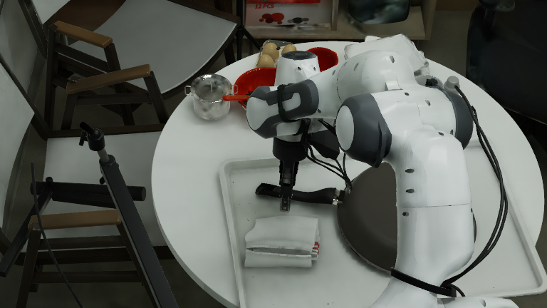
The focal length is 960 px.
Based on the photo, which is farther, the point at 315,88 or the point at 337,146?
the point at 337,146

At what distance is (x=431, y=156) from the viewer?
137.7 centimetres

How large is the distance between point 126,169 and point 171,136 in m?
0.42

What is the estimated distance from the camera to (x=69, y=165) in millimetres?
2711

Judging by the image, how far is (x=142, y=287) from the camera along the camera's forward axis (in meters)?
2.86

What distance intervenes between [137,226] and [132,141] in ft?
4.22

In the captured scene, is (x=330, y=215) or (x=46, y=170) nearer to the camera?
(x=330, y=215)

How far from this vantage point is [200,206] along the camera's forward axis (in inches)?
84.79

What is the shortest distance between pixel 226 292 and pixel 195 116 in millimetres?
520

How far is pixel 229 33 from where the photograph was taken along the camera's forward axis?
3010 millimetres

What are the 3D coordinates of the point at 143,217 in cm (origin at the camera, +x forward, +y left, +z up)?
(256.2, 34.6, -16.8)

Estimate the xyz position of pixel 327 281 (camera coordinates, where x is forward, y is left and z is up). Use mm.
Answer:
(2021, -115, -269)

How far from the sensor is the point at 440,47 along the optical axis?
362.4 cm

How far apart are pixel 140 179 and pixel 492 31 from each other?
1.13 m

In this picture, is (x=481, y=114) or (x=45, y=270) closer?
(x=481, y=114)

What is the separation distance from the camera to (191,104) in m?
2.37

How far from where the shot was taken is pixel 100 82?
8.565 ft
